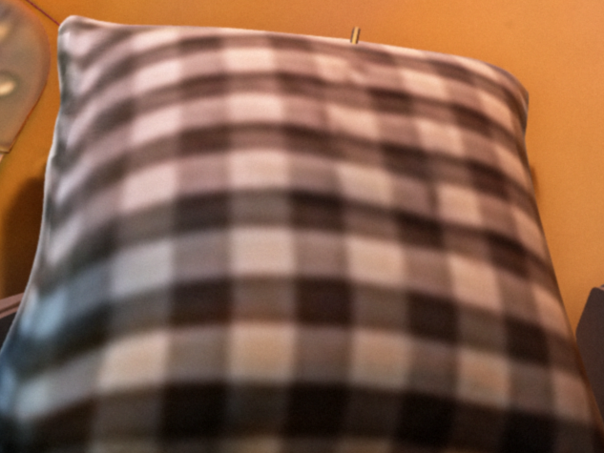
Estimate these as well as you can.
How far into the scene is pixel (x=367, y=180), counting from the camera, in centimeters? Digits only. 10.2
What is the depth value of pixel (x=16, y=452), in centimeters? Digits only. 8.3
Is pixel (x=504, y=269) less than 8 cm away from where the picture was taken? No.
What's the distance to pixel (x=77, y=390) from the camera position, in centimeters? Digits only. 8.4
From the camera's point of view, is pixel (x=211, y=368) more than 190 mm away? No.
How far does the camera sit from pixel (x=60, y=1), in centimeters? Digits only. 18.5
